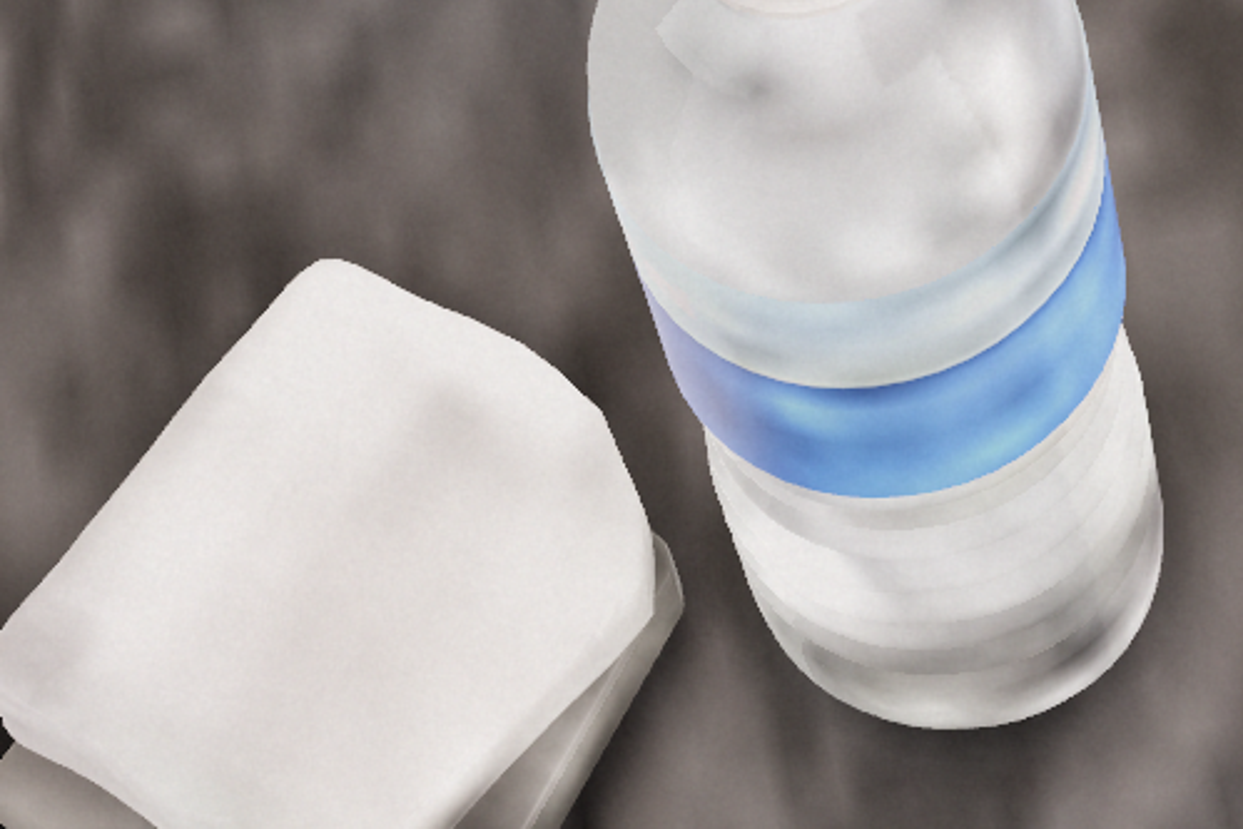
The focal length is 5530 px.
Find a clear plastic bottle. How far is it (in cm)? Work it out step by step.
Location: (900, 285)
Edges: (660, 334), (1120, 248)
Apparent span = √((1120 − 660)² + (334 − 248)²) = 468 px
True span ≈ 6.2 cm
Distance = focal length × true span / apparent span = 5530 × 6.2 / 468 = 73.3 cm
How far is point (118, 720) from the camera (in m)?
0.800
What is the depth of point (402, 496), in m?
0.816
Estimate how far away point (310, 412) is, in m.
0.822
